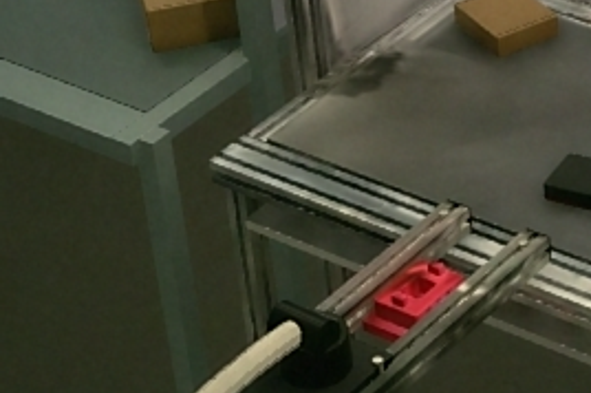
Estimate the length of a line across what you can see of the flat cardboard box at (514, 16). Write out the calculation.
Actual size: about 9.3 cm
Edges: (469, 33), (544, 5)
Size in the image = sqrt((544 - 469)^2 + (33 - 5)^2) = 80 px
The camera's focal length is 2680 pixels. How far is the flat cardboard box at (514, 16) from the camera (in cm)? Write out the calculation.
Depth = focal length * actual size / size in the image = 2680 * 9.3 / 80 = 311.6 cm
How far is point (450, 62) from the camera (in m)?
3.102
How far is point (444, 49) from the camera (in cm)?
312.7
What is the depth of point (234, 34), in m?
3.165
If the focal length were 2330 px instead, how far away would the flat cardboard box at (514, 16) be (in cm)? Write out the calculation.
Depth = focal length * actual size / size in the image = 2330 * 9.3 / 80 = 270.9 cm
